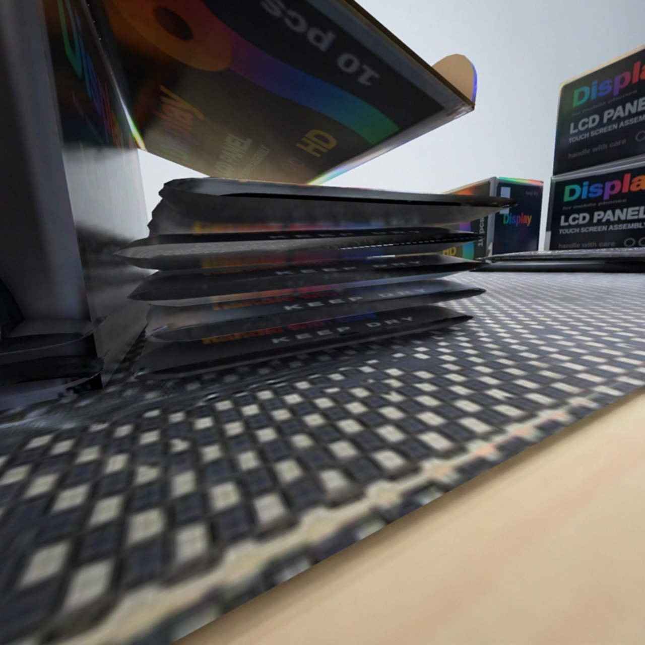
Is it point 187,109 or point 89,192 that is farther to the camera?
point 187,109

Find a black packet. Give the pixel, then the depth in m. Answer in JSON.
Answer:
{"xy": [267, 250], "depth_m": 0.223}

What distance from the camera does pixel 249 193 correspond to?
2.26 inches

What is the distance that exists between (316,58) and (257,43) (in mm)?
17

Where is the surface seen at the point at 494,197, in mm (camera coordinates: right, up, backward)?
(49, 35, -86)

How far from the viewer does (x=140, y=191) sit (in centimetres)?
17.8

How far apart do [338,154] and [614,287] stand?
16.5 centimetres

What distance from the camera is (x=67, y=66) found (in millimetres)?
63

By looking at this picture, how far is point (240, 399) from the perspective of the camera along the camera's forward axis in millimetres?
61

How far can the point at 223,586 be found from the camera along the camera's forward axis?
26 millimetres

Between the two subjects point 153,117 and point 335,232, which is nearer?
point 335,232

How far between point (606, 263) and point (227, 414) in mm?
304

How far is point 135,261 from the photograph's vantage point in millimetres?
60

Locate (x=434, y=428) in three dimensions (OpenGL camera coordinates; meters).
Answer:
(0.017, -0.016, -0.047)

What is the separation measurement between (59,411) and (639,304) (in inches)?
7.56

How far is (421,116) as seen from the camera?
0.095m

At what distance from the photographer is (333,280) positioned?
0.118m

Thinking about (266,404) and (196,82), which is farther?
(196,82)
